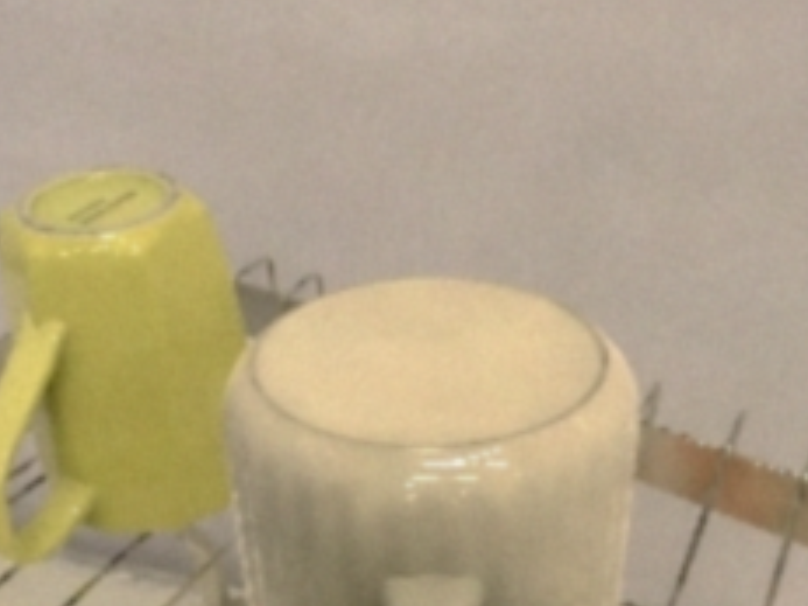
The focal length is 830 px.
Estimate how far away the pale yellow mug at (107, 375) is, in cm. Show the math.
Physical size ≈ 12.9 cm
Endpoints: (91, 528), (131, 165)
Size in the image = √((131 − 91)² + (528 − 165)²) = 365 px
Distance = focal length × physical size / size in the image = 830 × 12.9 / 365 = 29.3 cm
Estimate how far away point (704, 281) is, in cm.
47.2
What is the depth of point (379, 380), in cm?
16.1
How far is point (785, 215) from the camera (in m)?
0.439
